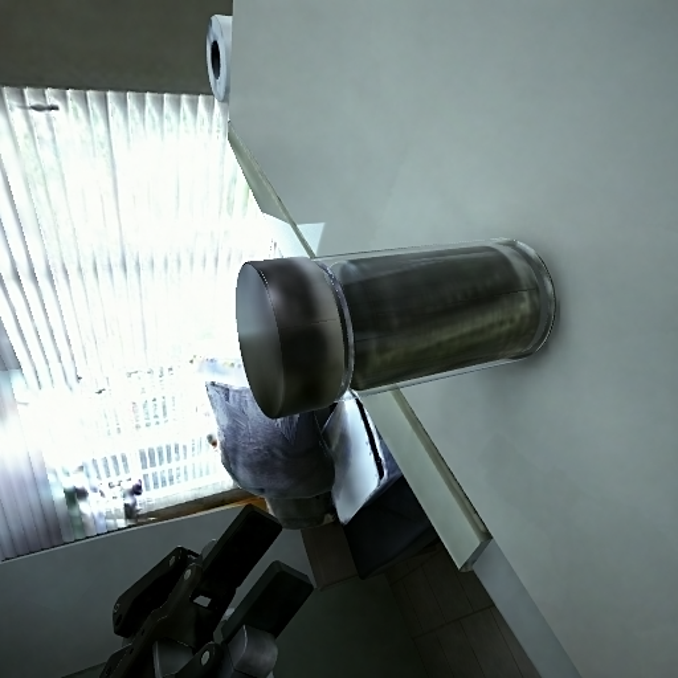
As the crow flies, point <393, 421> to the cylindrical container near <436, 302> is 5 inches.
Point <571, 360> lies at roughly 6 inches from the camera.
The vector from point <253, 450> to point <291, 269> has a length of 68 inches.
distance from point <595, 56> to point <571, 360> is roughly 3 inches
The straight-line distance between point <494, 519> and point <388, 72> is 8 inches.
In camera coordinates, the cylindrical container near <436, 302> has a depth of 6 inches.
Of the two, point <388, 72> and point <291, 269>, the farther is point <388, 72>.
